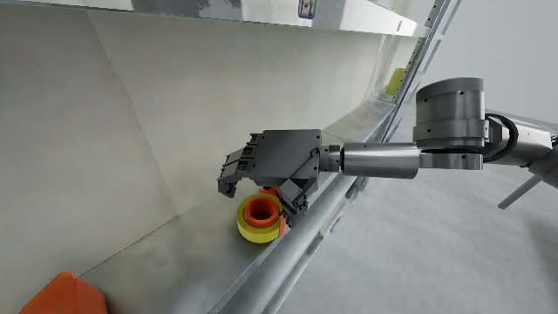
> How much distance separates the camera from the yellow tape roll seen at 261,235, in millimetres?
Roughly 345 millimeters.
> How far would I have to move to get from the yellow tape roll seen at 261,235 to the orange tape dispenser seen at 270,207 in a straight line, in millimetres?
About 74 millimeters, straight-line.
> Which is nearer to us in this shot, point 377,101 or point 187,247?
Point 187,247 is in front.
> Which is further into the scene, point 391,31 or point 405,149?
Point 391,31.
> How much distance separates the camera from the orange tape dispenser seen at 270,207, in millimetres?
407 millimeters.
> What distance separates point 227,210 from the camera, in millimetres?
It's 427 millimeters away.
> Point 425,132 is less than 500 millimeters from camera, true? Answer yes or no.
Yes
